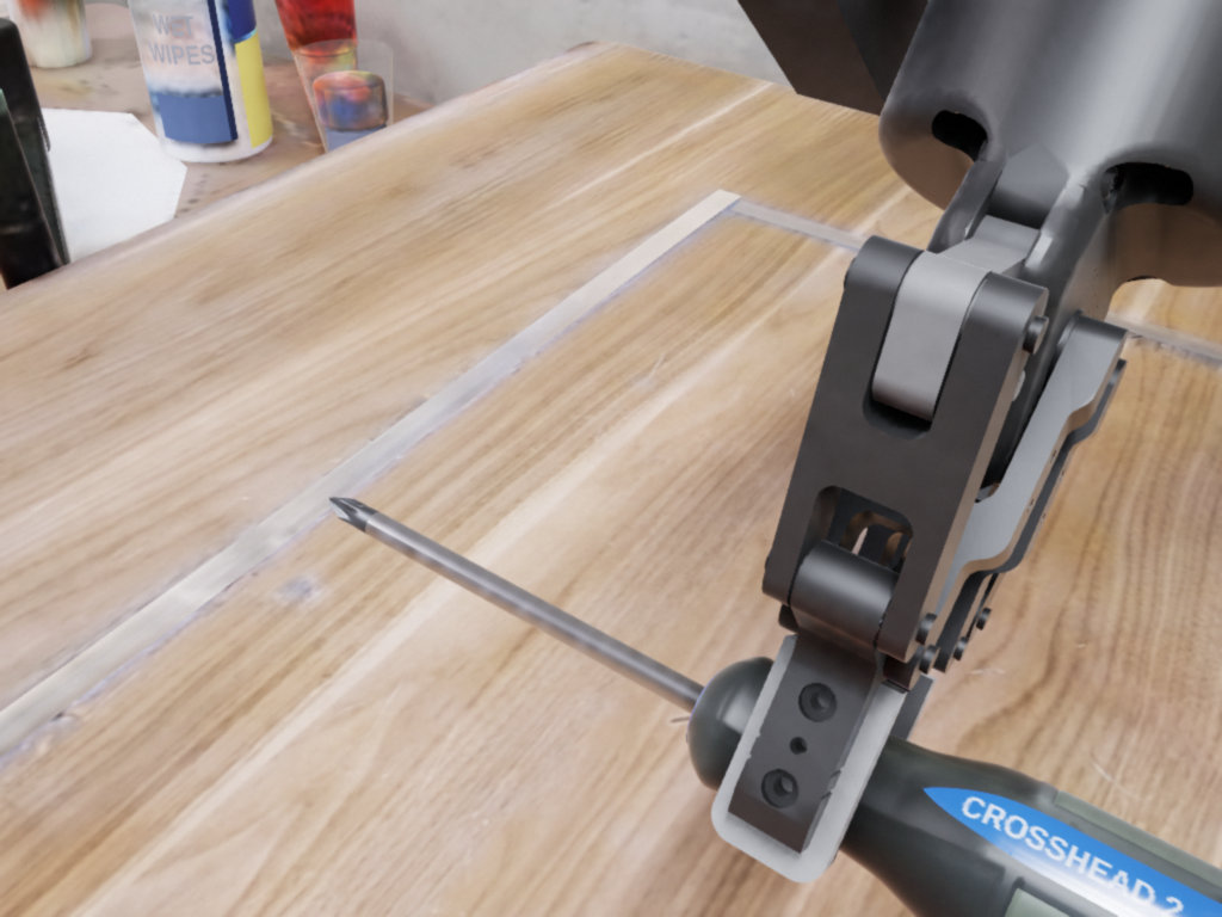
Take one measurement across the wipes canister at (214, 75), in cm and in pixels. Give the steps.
True size ≈ 10.3 cm
Edges: (146, 86), (263, 68)
Apparent size = √((263 − 146)² + (86 − 68)²) = 118 px
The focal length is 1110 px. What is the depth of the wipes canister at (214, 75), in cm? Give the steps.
Distance from the camera = focal length × true size ÷ apparent size = 1110 × 10.3 ÷ 118 = 96.9 cm
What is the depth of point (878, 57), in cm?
24.2
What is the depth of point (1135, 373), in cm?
59.6
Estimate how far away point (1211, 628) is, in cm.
44.9
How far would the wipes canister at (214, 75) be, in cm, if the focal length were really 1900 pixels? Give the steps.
Distance from the camera = focal length × true size ÷ apparent size = 1900 × 10.3 ÷ 118 = 165.8 cm
